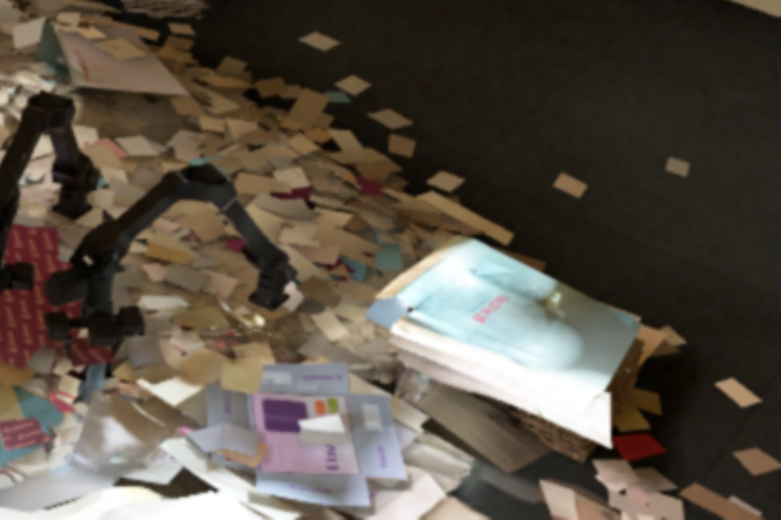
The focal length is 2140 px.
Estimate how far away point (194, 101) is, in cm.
510.0
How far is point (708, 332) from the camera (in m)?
4.686
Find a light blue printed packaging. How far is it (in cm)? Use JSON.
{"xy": [513, 321], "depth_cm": 421.0}
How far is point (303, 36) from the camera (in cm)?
568.9
